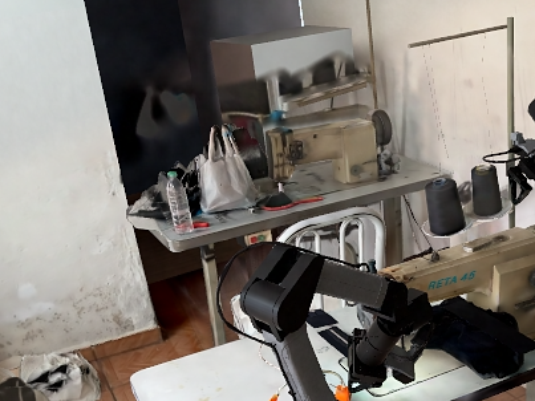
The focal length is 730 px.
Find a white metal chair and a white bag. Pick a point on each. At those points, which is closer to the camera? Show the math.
White metal chair: pixel (299, 226), depth: about 216.9 cm
White bag: pixel (234, 187), depth: about 268.6 cm
Depths: 216.9 < 268.6
Closer: white metal chair
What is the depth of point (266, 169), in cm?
289.4
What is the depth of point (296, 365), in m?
1.149
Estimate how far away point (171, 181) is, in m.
2.490
